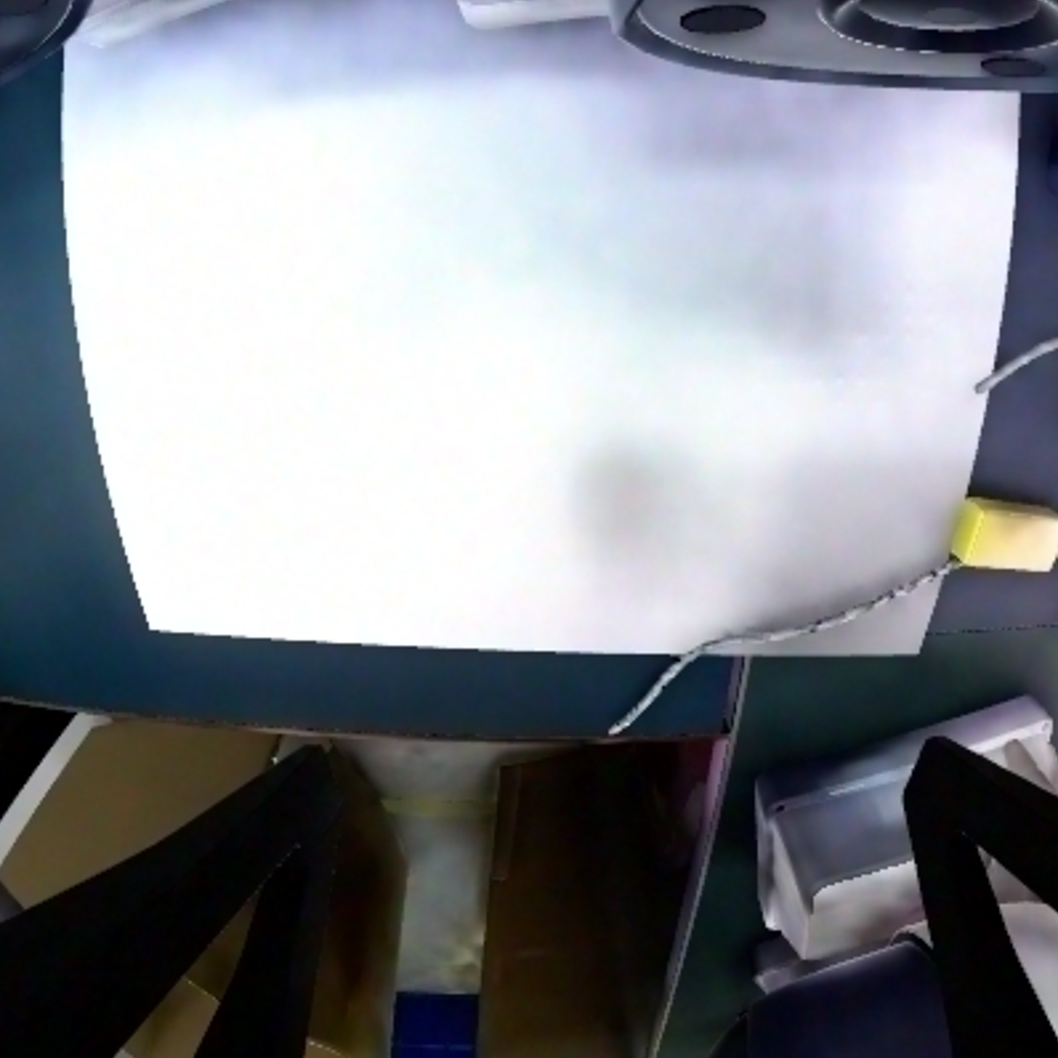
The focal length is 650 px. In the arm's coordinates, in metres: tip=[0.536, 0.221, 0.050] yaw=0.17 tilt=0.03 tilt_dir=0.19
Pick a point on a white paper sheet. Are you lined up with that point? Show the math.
White paper sheet: pixel (559, 269)
Where the gripper would land: (591, 485)
Gap right in the picture ≈ -0.008 m
Gap up in the picture ≈ 0.063 m
Picture right, in the arm's axes = (cos(yaw), sin(yaw)) = (cos(0.17), sin(0.17)) = (0.986, 0.169)
Picture up, in the arm's axes = (-sin(yaw), cos(yaw)) = (-0.169, 0.986)
Move = gap right · picture right + gap up · picture up = -0.008 · (0.986, 0.169) + 0.063 · (-0.169, 0.986) = (-0.019, 0.061) m
Target = tip + move = (0.536, 0.221) + (-0.019, 0.061) = (0.517, 0.282) m
Distance to move = √((-0.019)² + 0.061²) = 0.064 m
Lined up (within 0.02 m)? 0.064 ≥ 0.02, so no
